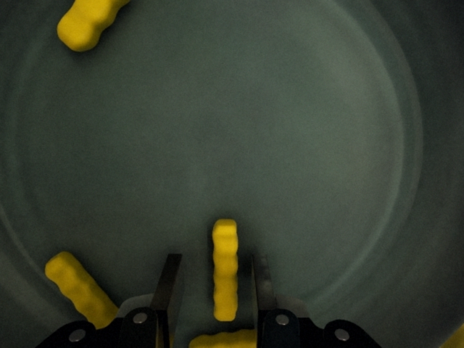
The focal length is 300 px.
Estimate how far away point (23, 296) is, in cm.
14.8
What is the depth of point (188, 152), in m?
0.136
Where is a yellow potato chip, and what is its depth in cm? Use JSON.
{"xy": [224, 228], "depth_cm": 13.5}
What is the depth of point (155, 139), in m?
0.134
